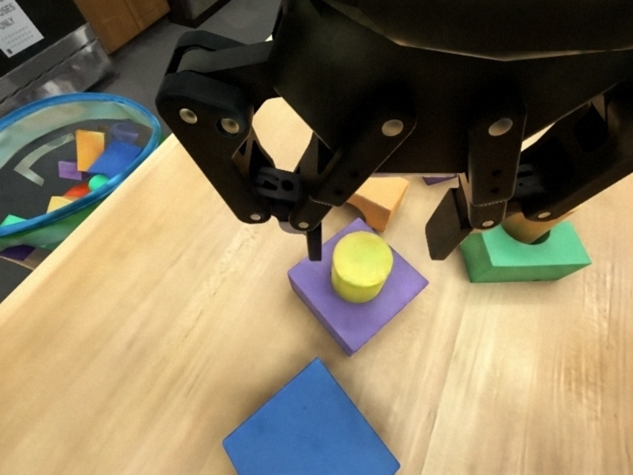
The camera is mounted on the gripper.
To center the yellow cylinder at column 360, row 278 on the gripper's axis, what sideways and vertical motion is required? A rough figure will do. 1 centimeter left, 1 centimeter down.
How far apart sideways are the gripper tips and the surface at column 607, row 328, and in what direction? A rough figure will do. 20 centimeters right.
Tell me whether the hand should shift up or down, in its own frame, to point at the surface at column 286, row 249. The gripper should go up.
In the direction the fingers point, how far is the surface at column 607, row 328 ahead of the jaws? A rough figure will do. 9 centimeters.
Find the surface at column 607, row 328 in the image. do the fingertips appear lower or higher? In the image, the fingertips appear higher than the surface at column 607, row 328.
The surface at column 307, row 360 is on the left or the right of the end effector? Left.
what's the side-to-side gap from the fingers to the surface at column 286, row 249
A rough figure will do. 6 centimeters left.
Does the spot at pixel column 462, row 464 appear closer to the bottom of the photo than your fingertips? Yes.
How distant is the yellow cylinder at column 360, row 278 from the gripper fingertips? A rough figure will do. 2 centimeters.
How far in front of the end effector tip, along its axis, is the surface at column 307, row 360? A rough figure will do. 9 centimeters.
